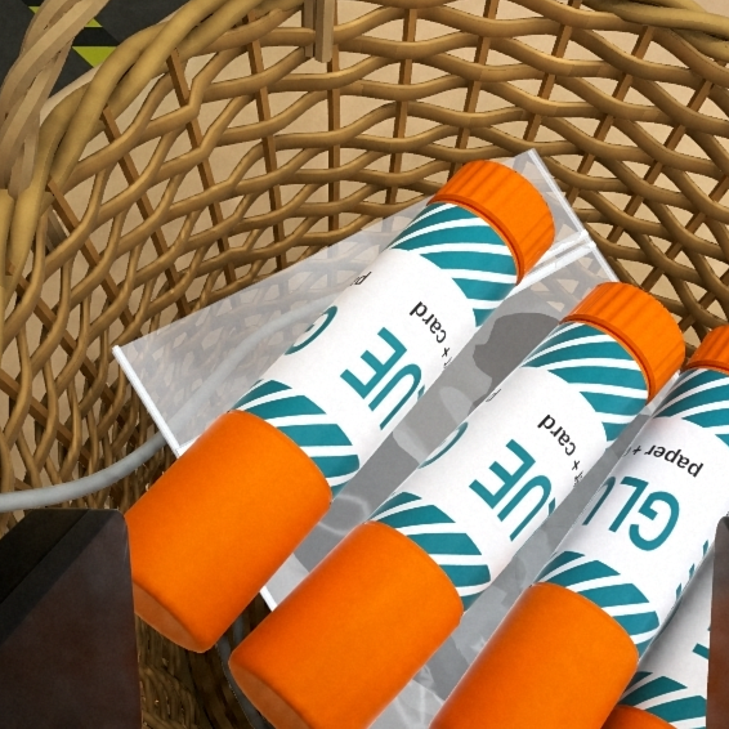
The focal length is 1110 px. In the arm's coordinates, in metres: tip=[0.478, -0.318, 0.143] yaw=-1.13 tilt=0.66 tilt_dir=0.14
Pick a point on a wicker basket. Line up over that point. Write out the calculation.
Wicker basket: pixel (35, 166)
Where the gripper would land: (351, 678)
Error right in the image: about -0.047 m
Error up in the image: about 0.067 m
Image right, in the arm's axes = (cos(yaw), sin(yaw)) = (cos(-1.13), sin(-1.13)) = (0.427, -0.904)
Image up, in the arm's axes = (-sin(yaw), cos(yaw)) = (0.904, 0.427)
Move = error right * image right + error up * image up = -0.047 * (0.427, -0.904) + 0.067 * (0.904, 0.427) = (0.040, 0.071) m
Goal = tip + move = (0.478, -0.318) + (0.040, 0.071) = (0.518, -0.247) m
Distance to move = sqrt(0.040^2 + 0.071^2) = 0.081 m
Already lined up (within 0.02 m)? 0.081 >= 0.02, so no
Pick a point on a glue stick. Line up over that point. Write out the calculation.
Glue stick: pixel (674, 508)
Where the gripper would land: (351, 678)
Error right in the image: about 0.047 m
Error up in the image: about 0.027 m
Image right, in the arm's axes = (cos(yaw), sin(yaw)) = (cos(-1.13), sin(-1.13)) = (0.427, -0.904)
Image up, in the arm's axes = (-sin(yaw), cos(yaw)) = (0.904, 0.427)
Move = error right * image right + error up * image up = 0.047 * (0.427, -0.904) + 0.027 * (0.904, 0.427) = (0.044, -0.031) m
Goal = tip + move = (0.478, -0.318) + (0.044, -0.031) = (0.522, -0.349) m
Distance to move = sqrt(0.044^2 + (-0.031)^2) = 0.054 m
Already lined up (within 0.02 m)? 0.054 >= 0.02, so no
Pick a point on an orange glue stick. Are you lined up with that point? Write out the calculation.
Orange glue stick: pixel (488, 227)
Where the gripper would land: (351, 678)
Error right in the image: about 0.018 m
Error up in the image: about 0.066 m
Image right, in the arm's axes = (cos(yaw), sin(yaw)) = (cos(-1.13), sin(-1.13)) = (0.427, -0.904)
Image up, in the arm's axes = (-sin(yaw), cos(yaw)) = (0.904, 0.427)
Move = error right * image right + error up * image up = 0.018 * (0.427, -0.904) + 0.066 * (0.904, 0.427) = (0.067, 0.012) m
Goal = tip + move = (0.478, -0.318) + (0.067, 0.012) = (0.545, -0.306) m
Distance to move = sqrt(0.067^2 + 0.012^2) = 0.068 m
Lined up (within 0.02 m)? 0.068 >= 0.02, so no
